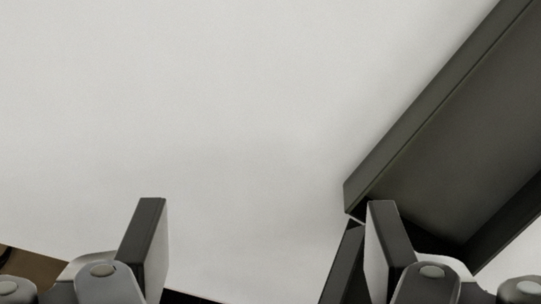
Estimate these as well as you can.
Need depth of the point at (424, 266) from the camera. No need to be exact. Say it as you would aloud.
six inches
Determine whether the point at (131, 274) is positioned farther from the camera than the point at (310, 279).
no
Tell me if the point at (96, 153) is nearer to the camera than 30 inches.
yes
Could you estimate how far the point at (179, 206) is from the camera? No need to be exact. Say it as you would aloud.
nineteen inches
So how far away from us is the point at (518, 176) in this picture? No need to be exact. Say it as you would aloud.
eighteen inches
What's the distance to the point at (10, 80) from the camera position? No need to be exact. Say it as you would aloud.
seventeen inches
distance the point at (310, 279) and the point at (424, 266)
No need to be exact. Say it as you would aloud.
fourteen inches
